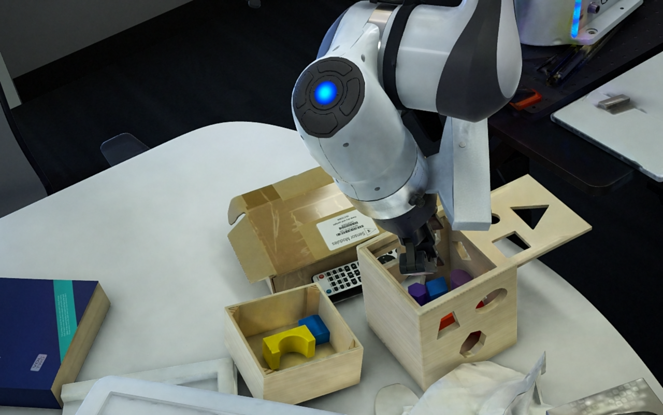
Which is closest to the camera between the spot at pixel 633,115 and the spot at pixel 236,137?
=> The spot at pixel 633,115.
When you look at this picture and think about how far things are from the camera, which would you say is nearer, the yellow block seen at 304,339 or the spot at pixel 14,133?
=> The yellow block seen at 304,339.
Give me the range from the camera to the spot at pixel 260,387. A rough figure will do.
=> 4 feet.
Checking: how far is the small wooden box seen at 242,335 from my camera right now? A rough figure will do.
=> 4 feet.
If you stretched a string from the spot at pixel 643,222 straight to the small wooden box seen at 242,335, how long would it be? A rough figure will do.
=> 5 feet.
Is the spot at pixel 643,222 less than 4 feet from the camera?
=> No.
